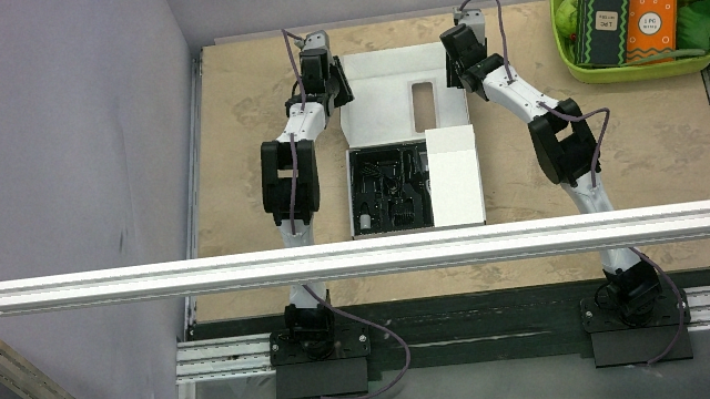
Input: Give the 3D distance separating the long green vegetable located at [688, 51] and the green basket located at [596, 78]. (Unit: metres) Answer in a sentence.
Output: The direct distance between the long green vegetable located at [688, 51] and the green basket located at [596, 78] works out to 0.20 m.
Input: Give me the range from the camera to the green basket located at [596, 78]. (Unit: metres) Answer in a sentence.
Output: The camera's distance to the green basket located at [596, 78] comes out to 2.21 m.
Input: What's the depth to the point at [549, 40]? (Unit: metres) Answer in a sentence.
Output: From where the picture was taken, the point at [549, 40] is about 2.32 m away.
Input: Give the depth of the black moulded tray located at [388, 163] relative to the camera. (Unit: metres) Answer in a sentence.
Output: Looking through the camera, the black moulded tray located at [388, 163] is about 2.21 m away.
